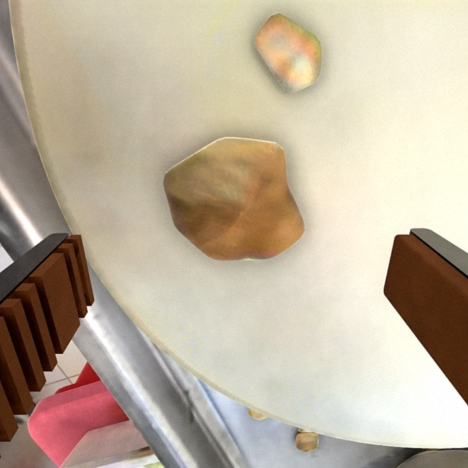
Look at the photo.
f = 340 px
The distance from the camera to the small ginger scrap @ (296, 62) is 0.10 m.
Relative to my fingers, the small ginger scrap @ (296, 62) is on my right.
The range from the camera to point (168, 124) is 0.12 m.
